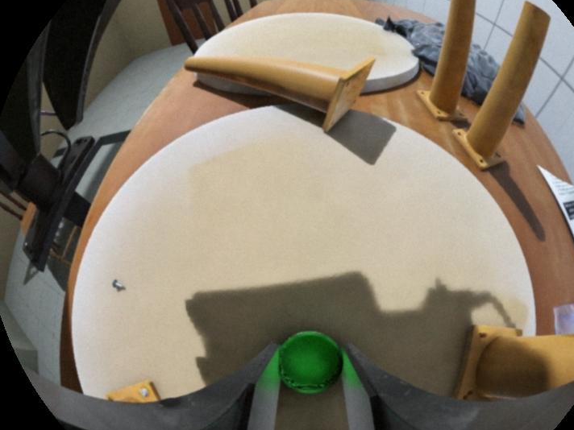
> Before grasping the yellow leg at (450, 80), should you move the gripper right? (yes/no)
yes
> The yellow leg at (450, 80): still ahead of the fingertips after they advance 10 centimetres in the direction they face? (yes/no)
yes
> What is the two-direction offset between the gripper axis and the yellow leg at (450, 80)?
16.5 centimetres to the right and 16.1 centimetres up
